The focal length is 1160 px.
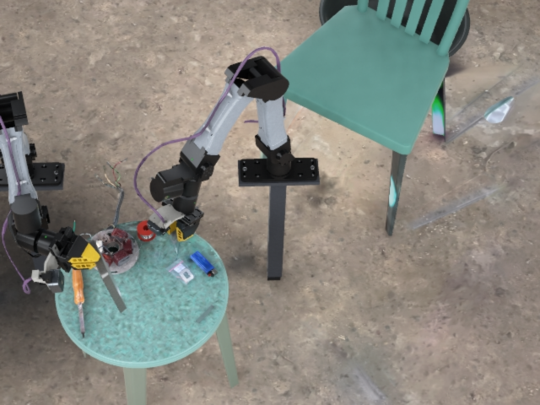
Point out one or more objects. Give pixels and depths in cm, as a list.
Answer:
- stator plate (127, 258): 283.5 cm
- teal chair (341, 83): 330.3 cm
- blue lighter (210, 268): 284.5 cm
- sleeved wiring harness (121, 197): 297.7 cm
- orange handled soldering iron (78, 288): 278.8 cm
- clear zip bag (175, 267): 285.4 cm

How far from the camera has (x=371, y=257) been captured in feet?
11.339

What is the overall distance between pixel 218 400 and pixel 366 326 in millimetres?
479

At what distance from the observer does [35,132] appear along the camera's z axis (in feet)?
12.218

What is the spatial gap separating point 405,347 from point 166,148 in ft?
3.312

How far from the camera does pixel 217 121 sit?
2.689 metres

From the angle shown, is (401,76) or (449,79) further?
(449,79)

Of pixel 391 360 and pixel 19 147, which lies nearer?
pixel 19 147

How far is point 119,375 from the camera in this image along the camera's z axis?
3.194 m

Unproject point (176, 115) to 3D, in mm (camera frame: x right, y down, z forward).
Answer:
(-303, -284, 3781)

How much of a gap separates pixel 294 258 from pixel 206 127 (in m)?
0.854

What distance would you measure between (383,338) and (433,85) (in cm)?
73.2

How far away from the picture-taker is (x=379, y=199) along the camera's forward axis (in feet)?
11.777

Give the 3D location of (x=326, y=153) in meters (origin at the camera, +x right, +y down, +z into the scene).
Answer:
(0.181, -0.157, 3.699)

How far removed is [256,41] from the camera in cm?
399.5

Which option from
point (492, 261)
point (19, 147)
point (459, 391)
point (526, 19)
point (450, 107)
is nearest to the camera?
point (19, 147)

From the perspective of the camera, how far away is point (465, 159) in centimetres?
369.1

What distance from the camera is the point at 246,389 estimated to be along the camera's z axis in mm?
3180
